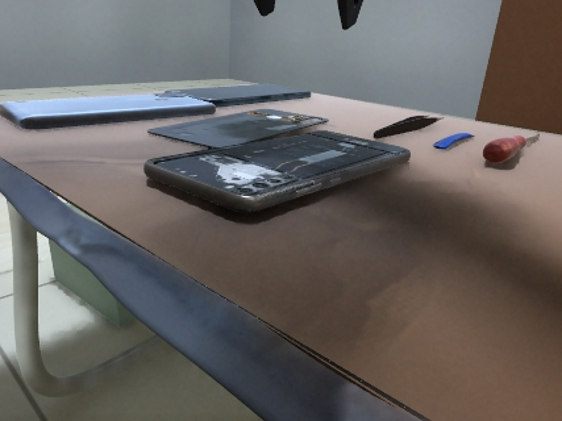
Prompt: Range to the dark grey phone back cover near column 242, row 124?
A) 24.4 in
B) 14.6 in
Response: B) 14.6 in

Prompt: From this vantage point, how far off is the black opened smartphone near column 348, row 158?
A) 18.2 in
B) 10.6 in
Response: B) 10.6 in

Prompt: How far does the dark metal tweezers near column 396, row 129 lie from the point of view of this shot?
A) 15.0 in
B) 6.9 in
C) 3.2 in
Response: A) 15.0 in

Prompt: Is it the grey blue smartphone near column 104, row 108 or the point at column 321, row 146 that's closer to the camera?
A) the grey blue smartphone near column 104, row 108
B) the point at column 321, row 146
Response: B) the point at column 321, row 146

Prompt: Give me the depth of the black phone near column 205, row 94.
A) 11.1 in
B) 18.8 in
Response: B) 18.8 in

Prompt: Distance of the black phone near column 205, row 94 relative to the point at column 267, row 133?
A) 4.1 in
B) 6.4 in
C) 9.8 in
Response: B) 6.4 in

